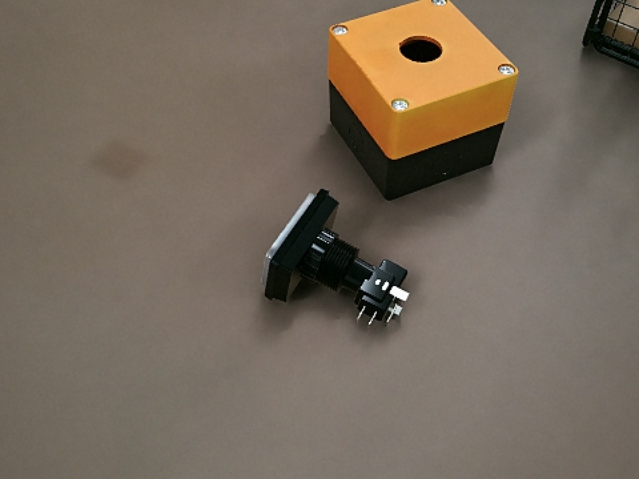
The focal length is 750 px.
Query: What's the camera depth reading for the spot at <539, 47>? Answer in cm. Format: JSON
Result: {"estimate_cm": 49}
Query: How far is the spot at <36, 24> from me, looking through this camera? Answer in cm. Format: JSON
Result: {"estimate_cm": 50}
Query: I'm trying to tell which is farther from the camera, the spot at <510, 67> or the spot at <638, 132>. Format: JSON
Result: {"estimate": "spot at <638, 132>"}
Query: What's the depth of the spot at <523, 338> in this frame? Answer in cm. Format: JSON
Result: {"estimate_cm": 35}
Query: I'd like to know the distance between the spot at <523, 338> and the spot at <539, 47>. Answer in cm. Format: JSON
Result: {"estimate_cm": 22}
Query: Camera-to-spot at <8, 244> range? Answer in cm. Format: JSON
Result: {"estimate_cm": 39}
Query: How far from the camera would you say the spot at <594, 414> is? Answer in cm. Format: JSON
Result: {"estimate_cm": 33}
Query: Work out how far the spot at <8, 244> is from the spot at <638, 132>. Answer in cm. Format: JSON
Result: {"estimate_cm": 36}
